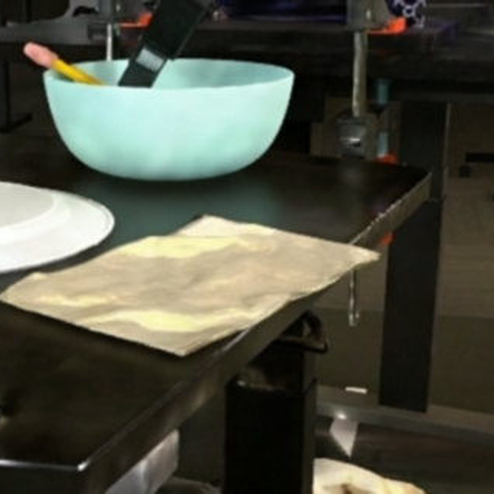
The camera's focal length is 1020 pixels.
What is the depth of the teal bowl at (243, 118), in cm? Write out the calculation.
True size ≈ 15.0 cm
Opposite edges: (54, 119), (282, 119)
Apparent size = 282 - 54 = 228 px
Distance from the camera = focal length · true size / apparent size = 1020 · 15.0 / 228 = 67.1 cm
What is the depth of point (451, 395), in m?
1.996
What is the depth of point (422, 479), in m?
1.689
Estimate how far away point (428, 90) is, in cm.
83.7
